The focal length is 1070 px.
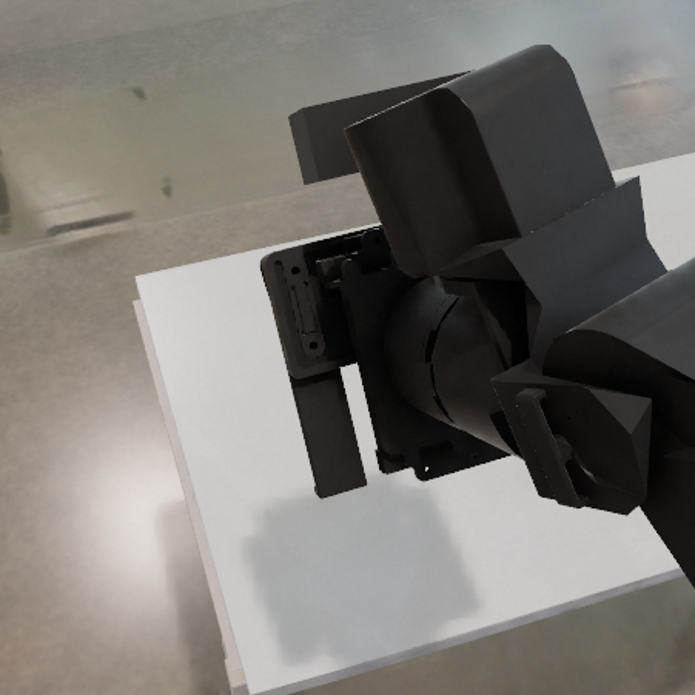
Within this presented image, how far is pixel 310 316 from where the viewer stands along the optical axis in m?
0.417

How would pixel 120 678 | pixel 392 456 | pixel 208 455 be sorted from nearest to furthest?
pixel 392 456
pixel 208 455
pixel 120 678

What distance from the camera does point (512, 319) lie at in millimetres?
304

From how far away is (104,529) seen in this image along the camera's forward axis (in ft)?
5.284

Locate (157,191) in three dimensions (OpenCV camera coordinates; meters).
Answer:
(-0.376, -0.309, 2.127)

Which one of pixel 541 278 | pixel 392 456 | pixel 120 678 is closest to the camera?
pixel 541 278

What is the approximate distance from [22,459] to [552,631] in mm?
855

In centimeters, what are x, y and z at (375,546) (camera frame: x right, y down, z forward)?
(1.9, 13.8, 74.3)

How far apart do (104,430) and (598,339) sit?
1559 mm

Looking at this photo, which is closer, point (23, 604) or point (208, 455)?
point (208, 455)

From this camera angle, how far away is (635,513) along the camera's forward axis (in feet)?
2.493

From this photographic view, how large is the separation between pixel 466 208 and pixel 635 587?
507 mm

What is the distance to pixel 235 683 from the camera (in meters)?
0.693

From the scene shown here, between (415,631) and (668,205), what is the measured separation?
19.11 inches

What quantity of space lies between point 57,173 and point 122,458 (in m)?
0.743

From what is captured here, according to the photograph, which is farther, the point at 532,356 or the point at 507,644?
the point at 507,644

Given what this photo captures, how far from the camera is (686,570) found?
261mm

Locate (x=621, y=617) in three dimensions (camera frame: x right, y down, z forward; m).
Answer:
(0.387, 0.380, 1.515)

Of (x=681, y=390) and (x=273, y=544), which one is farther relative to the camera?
(x=273, y=544)

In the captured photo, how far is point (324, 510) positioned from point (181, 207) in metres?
1.424

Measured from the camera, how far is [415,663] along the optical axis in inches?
57.83

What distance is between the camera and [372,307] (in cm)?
40.5

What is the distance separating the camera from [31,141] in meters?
2.236
